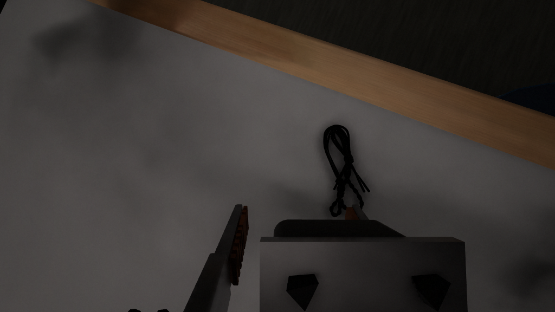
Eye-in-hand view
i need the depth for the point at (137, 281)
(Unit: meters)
The depth is 0.176 meters.

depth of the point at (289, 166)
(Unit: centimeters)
Maybe 16.9 centimeters.

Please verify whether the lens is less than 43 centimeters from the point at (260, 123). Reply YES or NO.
YES.

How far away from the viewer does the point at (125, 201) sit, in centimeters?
It's 18.3 centimeters away.

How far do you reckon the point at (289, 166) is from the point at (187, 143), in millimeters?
It comes to 91 millimeters.

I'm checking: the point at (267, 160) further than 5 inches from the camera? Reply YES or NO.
YES.

